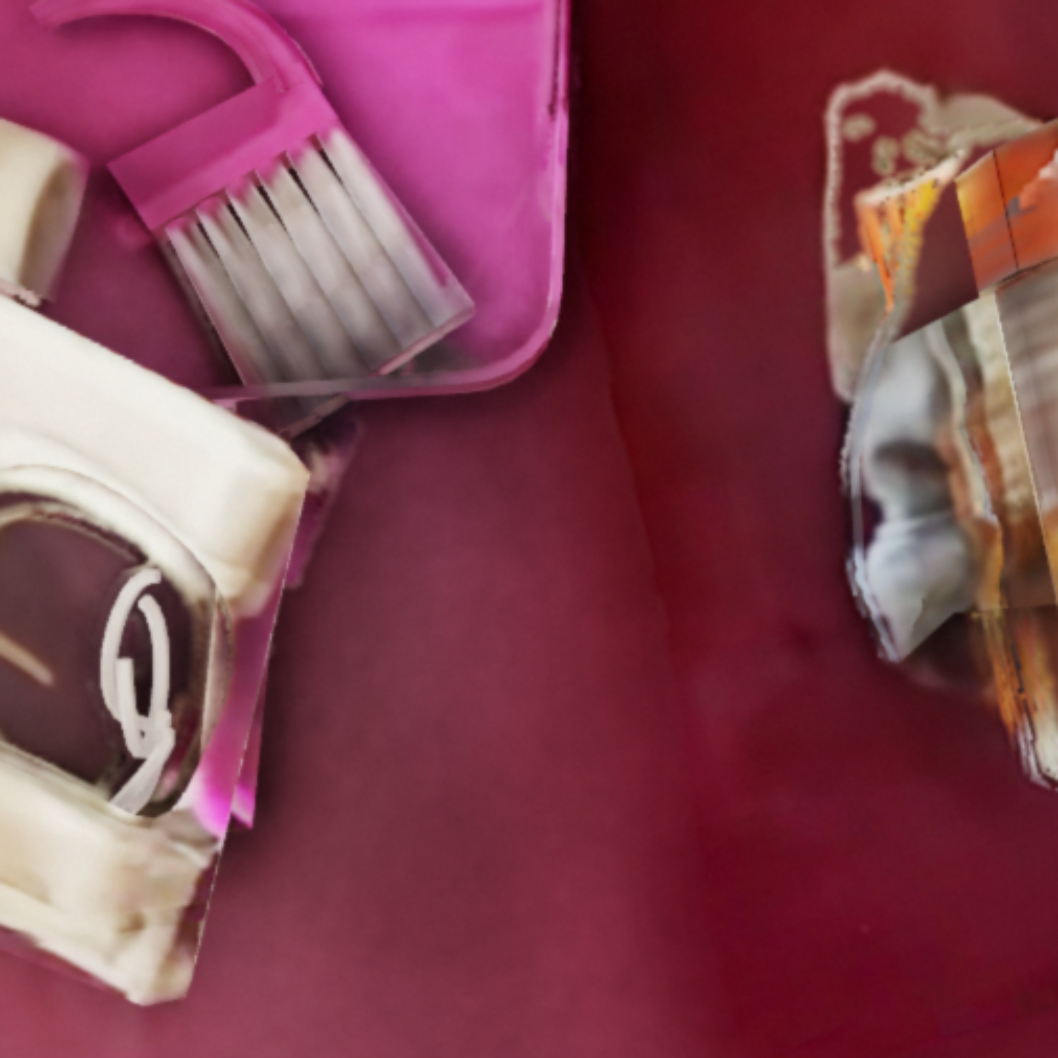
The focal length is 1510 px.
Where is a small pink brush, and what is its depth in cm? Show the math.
Position in the image: (389, 289)
Opposite edges: (148, 229), (332, 107)
Apparent size = √((332 − 148)² + (229 − 107)²) = 221 px
True size ≈ 4.8 cm
Depth = focal length × true size / apparent size = 1510 × 4.8 / 221 = 32.8 cm
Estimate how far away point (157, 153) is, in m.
0.328
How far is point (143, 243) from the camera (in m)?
0.342
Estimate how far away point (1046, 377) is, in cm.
29.2
